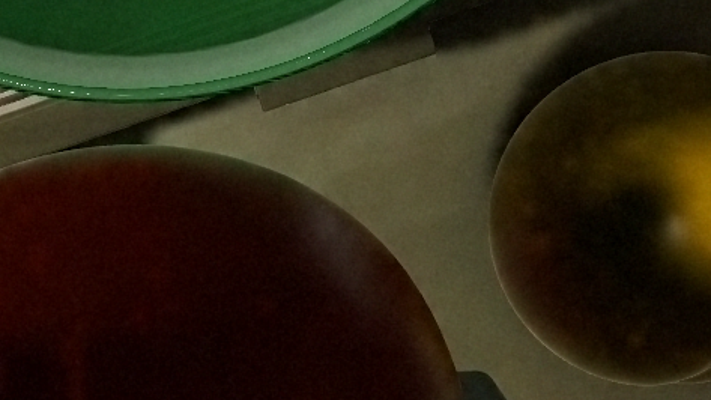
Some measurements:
(1) How far away from the viewer does the yellow orange fruit at (606, 242) sit?
Solution: 0.235 m
(2) Would pixel (451, 321) be farther from the viewpoint than pixel (708, 272)?
Solution: yes
(3) From where this photo was taken, how far away is pixel (248, 238)?
Solution: 0.132 m
(4) What's the distance between pixel (708, 272) and pixel (553, 96)?
Solution: 0.043 m
(5) Please tell me the depth of pixel (372, 163) as seen from the camera.
Solution: 0.282 m
